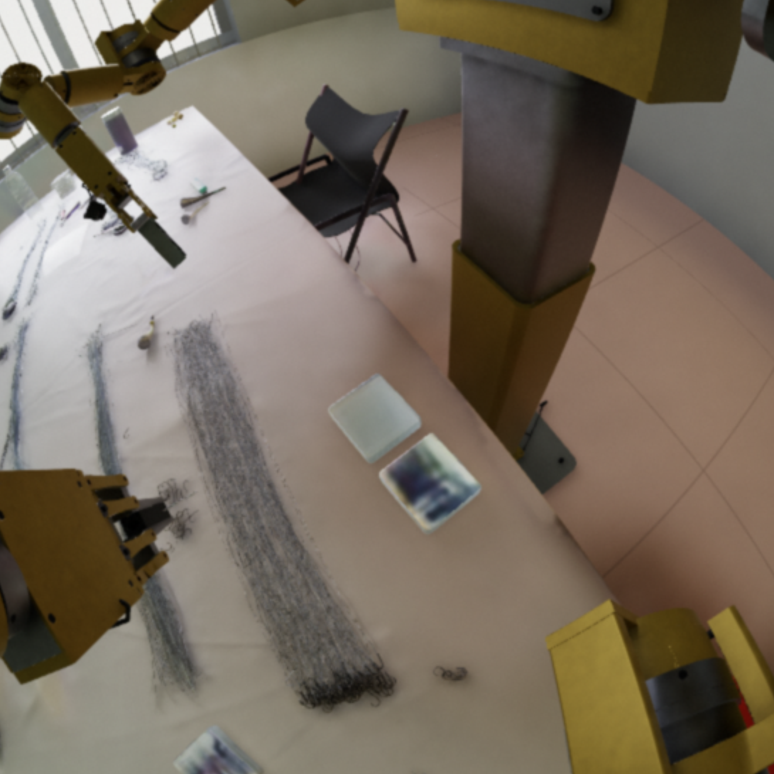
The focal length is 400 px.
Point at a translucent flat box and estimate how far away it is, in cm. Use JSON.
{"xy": [378, 419], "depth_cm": 40.2}
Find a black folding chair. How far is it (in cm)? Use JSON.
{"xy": [327, 200], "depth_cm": 141.4}
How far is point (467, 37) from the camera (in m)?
0.250
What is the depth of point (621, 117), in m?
0.276
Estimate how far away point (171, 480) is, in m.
0.406
